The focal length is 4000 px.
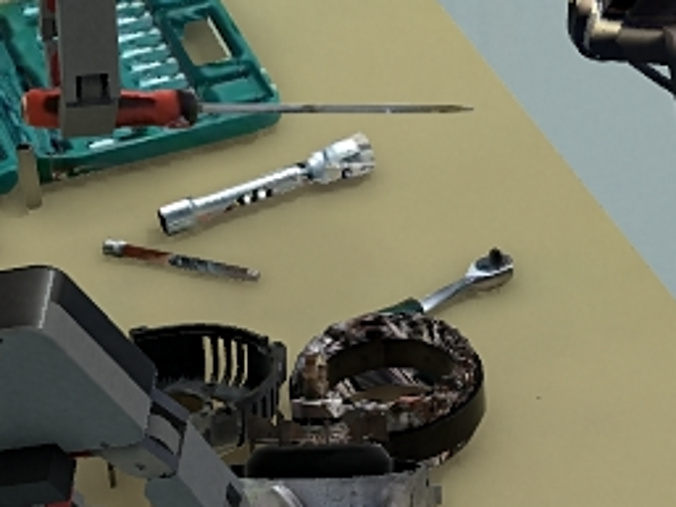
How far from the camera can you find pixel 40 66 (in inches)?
119.99

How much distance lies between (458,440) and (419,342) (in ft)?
0.30

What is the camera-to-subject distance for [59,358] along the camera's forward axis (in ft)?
6.56

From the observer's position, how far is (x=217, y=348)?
2681 millimetres

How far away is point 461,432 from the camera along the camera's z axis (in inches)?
102.20

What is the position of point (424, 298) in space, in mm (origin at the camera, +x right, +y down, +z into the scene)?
(60, 31, 2753)

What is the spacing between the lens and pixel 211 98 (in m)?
2.98

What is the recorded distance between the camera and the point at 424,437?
2578 millimetres

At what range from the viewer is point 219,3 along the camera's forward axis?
10.152 feet

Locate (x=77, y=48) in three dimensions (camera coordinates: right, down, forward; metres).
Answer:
(-0.167, -0.131, 2.576)

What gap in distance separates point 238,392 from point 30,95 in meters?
0.24

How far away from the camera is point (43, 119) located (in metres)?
2.65

